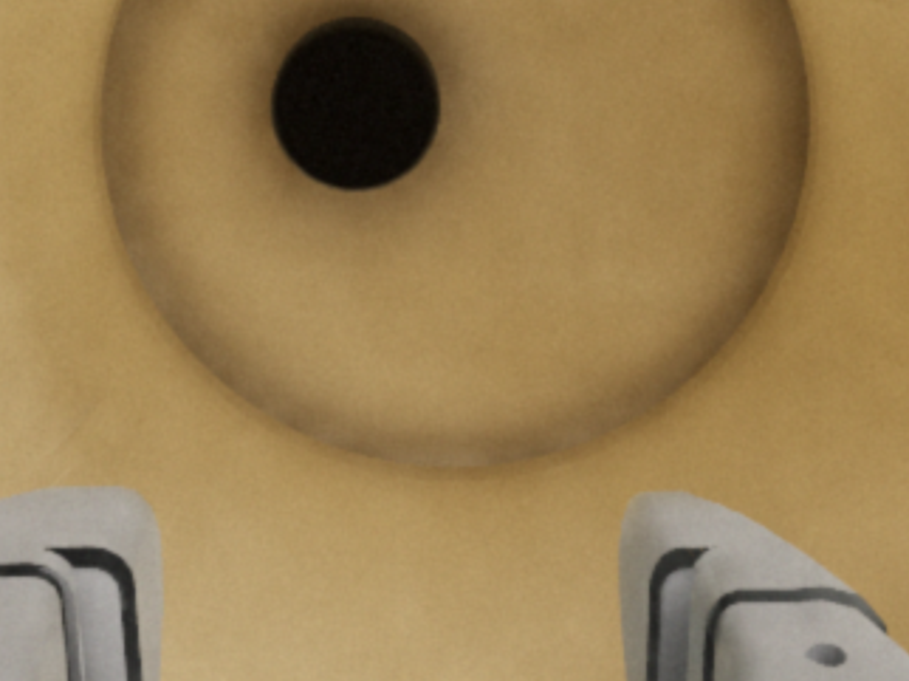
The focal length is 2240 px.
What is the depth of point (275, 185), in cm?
18.0
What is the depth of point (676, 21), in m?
0.176
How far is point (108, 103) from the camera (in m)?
0.178
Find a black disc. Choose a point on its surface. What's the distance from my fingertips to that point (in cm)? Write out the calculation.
Where the fingertips would meet: pixel (221, 540), depth ≈ 9.1 cm
Black disc: pixel (326, 97), depth ≈ 17.2 cm
Forward = object depth − fingertip depth = 17.2 − 9.1 = 8.1 cm
Right of the fingertips ≈ 0.3 cm
Down from the fingertips ≈ -1.8 cm
Straight-line distance = √(forward² + right² + down²) = √(8.1² + 0.3² + (-1.8)²) = 8.3 cm
